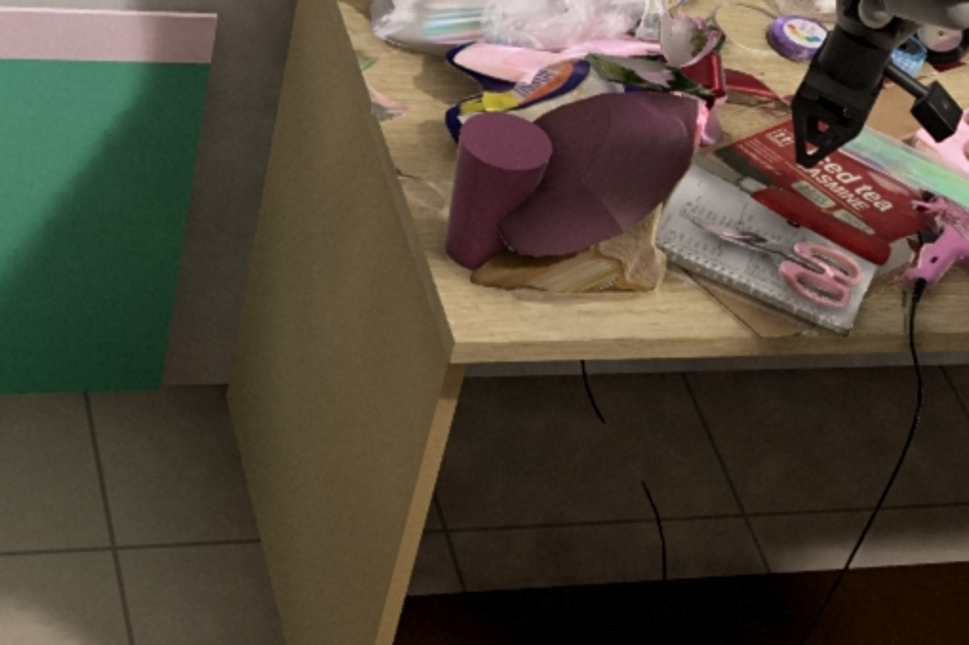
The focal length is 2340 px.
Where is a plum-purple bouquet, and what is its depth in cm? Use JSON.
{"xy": [591, 181], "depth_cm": 200.4}
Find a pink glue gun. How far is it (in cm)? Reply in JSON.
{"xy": [939, 250], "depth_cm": 220.9}
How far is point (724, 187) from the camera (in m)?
2.211
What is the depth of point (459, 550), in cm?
283.1
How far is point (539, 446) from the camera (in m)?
3.003
